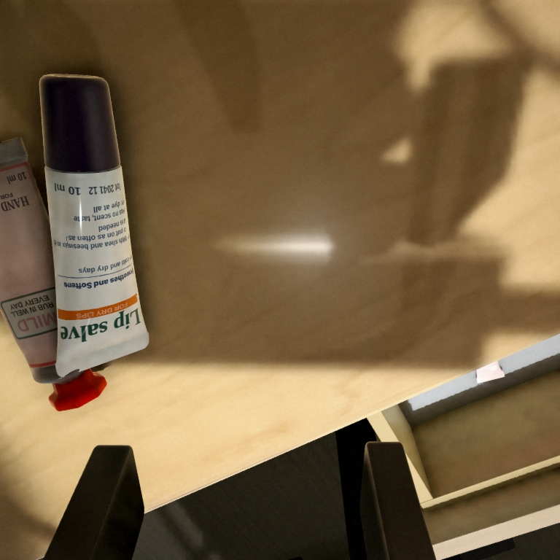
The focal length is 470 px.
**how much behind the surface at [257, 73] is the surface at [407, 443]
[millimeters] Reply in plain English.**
The surface at [407, 443] is 260 millimeters farther back.

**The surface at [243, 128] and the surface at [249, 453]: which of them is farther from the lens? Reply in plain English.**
The farther one is the surface at [249, 453].

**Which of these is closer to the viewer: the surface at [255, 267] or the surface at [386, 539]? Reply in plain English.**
Closer: the surface at [386, 539]

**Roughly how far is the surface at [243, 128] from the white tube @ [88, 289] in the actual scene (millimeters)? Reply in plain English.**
roughly 61 millimeters

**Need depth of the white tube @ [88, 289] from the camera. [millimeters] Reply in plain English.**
Looks like 130 millimeters.

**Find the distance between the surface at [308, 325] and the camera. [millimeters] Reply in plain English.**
Around 154 millimeters.

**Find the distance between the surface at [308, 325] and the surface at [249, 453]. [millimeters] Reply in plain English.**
Around 61 millimeters, point to point.

